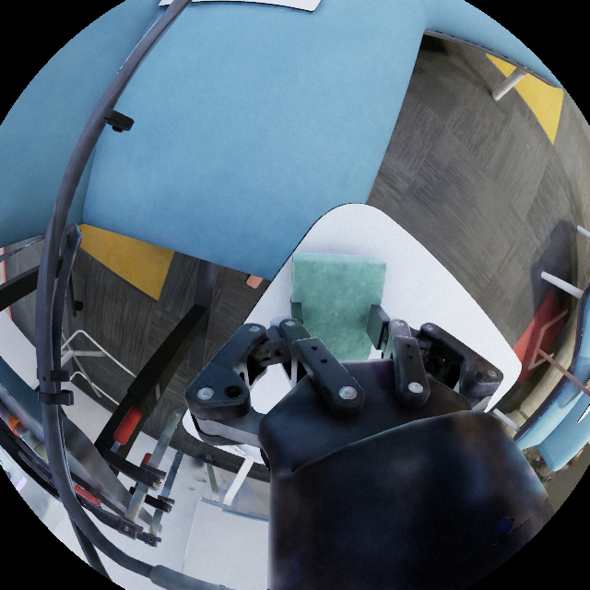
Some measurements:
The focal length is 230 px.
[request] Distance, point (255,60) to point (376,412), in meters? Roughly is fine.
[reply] My estimate is 0.42 m.
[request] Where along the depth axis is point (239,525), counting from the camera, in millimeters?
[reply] 773 mm.
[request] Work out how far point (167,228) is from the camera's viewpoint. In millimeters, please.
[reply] The depth is 331 mm.
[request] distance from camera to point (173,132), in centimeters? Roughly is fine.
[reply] Estimated at 26 cm.
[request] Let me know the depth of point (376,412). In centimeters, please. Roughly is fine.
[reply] 7 cm.
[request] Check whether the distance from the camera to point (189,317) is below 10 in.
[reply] No.
